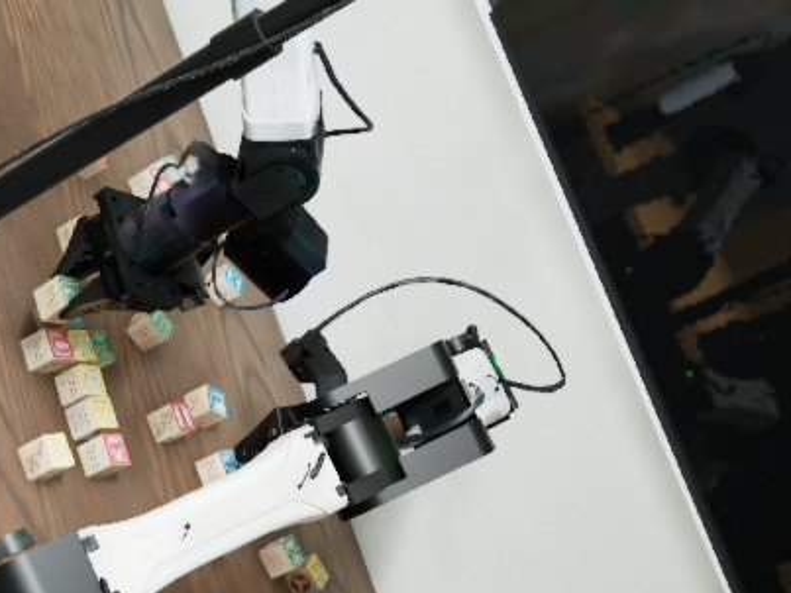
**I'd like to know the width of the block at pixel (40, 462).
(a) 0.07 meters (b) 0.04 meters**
b

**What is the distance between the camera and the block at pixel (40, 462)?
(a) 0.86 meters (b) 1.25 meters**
b

